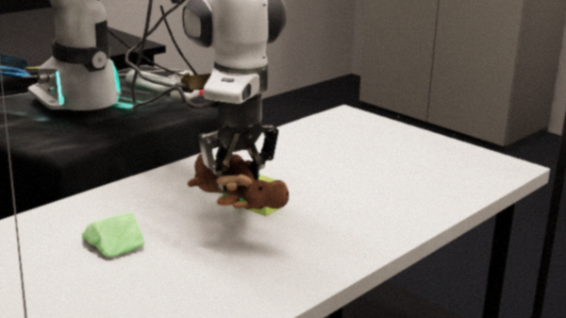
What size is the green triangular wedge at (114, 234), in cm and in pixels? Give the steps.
True size: about 9.0 cm
Endpoints: (89, 243), (139, 226)
Size in pixels = sqrt((139 - 89)^2 + (243 - 226)^2) = 53 px
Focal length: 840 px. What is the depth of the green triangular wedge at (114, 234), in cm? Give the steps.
Distance = focal length * true size / size in pixels = 840 * 9.0 / 53 = 142.6 cm
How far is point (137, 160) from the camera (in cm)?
181.8
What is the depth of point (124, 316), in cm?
127.0
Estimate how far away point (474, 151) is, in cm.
198.1
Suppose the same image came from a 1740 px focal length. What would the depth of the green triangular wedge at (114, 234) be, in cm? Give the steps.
Distance = focal length * true size / size in pixels = 1740 * 9.0 / 53 = 295.5 cm
